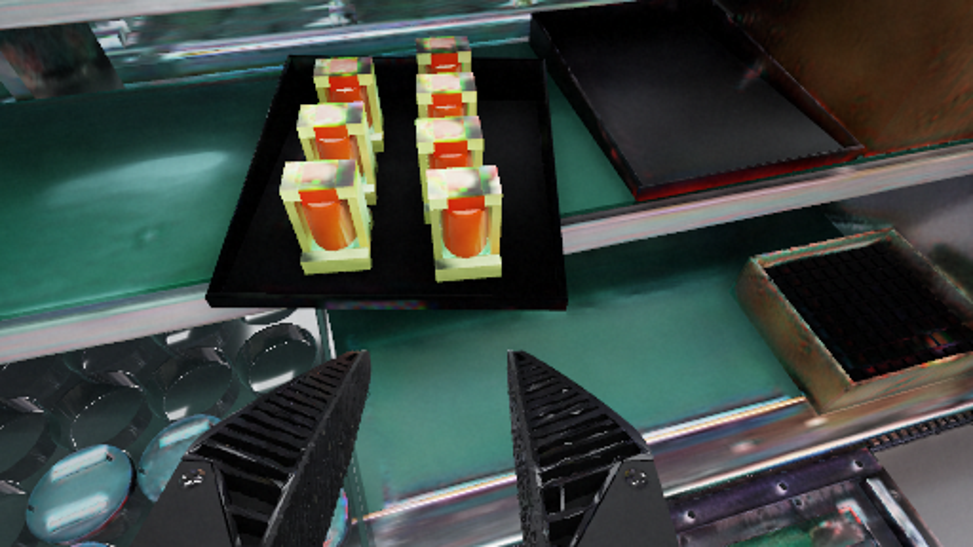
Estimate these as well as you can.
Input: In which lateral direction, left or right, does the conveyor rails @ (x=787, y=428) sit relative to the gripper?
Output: Right.
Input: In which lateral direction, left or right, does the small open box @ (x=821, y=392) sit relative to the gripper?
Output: Right.
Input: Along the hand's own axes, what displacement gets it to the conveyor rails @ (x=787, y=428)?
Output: 25.1 cm to the right / 20.5 cm down / 16.3 cm forward.
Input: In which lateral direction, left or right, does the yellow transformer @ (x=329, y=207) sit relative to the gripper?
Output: Left.
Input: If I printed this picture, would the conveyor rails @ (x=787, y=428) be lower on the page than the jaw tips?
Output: Yes.
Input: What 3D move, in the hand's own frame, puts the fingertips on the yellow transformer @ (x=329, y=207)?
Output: 5.6 cm to the left / 1.2 cm up / 8.9 cm forward.
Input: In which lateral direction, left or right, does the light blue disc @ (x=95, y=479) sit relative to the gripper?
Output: Left.
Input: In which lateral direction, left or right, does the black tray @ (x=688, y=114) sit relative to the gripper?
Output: Right.
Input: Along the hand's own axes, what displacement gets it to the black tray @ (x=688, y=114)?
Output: 15.5 cm to the right / 1.9 cm up / 23.9 cm forward.
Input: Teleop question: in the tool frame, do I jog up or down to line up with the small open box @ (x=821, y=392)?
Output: Down.
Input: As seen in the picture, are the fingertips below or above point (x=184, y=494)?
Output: Above.
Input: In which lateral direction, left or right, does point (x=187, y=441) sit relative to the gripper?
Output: Left.
